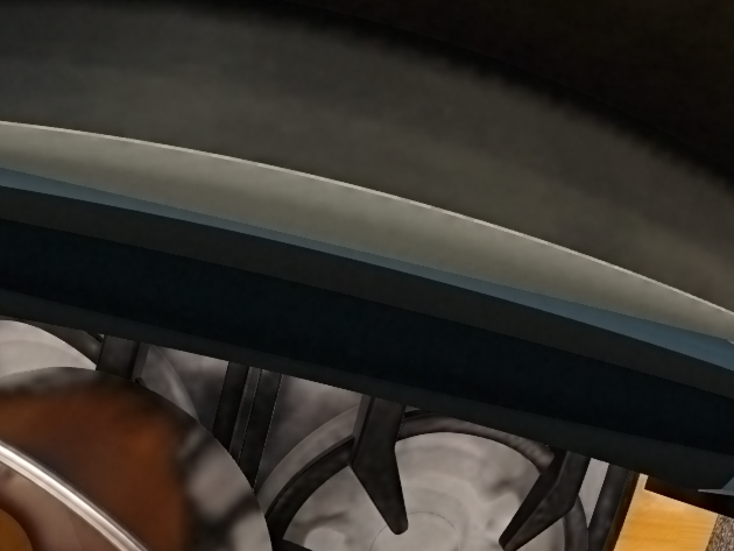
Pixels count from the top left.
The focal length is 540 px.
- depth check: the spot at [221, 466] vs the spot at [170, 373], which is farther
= spot at [170, 373]
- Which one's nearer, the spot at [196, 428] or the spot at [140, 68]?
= spot at [140, 68]
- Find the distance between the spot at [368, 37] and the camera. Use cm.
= 7.9
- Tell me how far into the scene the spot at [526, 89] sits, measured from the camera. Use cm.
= 8.3
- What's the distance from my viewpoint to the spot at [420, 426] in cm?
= 15.0
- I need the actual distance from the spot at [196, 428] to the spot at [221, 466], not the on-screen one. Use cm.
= 1.0
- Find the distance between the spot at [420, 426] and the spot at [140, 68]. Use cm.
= 11.9
